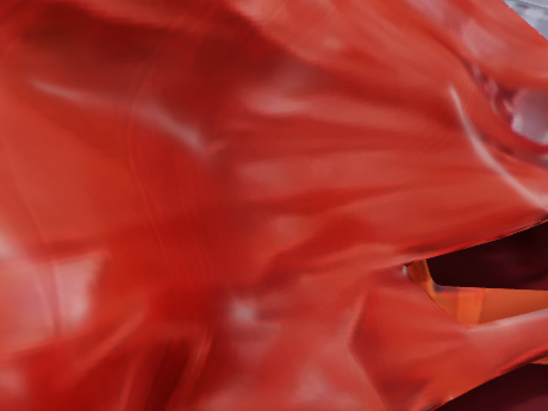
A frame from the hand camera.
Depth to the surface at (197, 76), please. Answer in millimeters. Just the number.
165
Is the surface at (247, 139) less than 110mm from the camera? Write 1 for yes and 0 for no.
0
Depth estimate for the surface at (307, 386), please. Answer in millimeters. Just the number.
163
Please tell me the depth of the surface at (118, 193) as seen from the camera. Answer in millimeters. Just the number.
147
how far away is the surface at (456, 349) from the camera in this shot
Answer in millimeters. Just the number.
171
